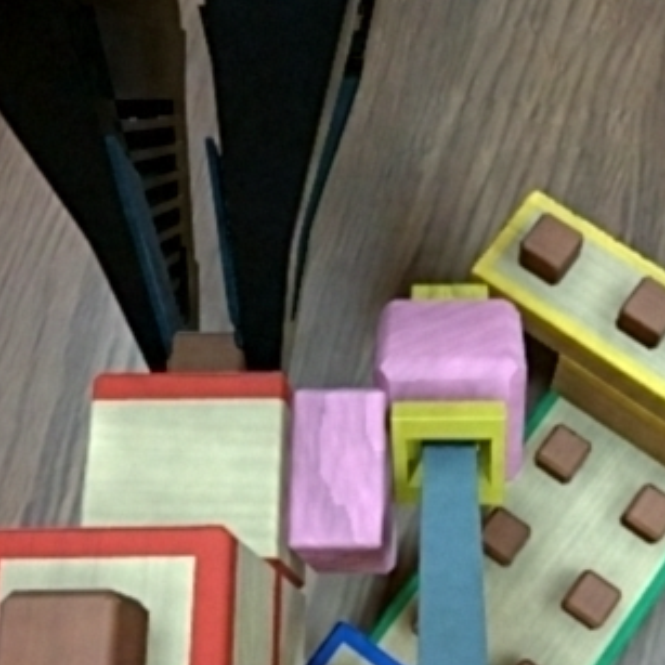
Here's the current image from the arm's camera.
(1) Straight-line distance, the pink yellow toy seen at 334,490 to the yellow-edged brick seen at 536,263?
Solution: 13 cm.
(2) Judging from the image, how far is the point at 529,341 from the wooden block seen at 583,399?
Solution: 4 cm.
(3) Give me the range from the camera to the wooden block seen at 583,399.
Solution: 28 cm.
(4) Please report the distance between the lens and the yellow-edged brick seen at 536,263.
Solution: 25 cm.
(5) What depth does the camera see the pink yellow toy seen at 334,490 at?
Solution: 15 cm.
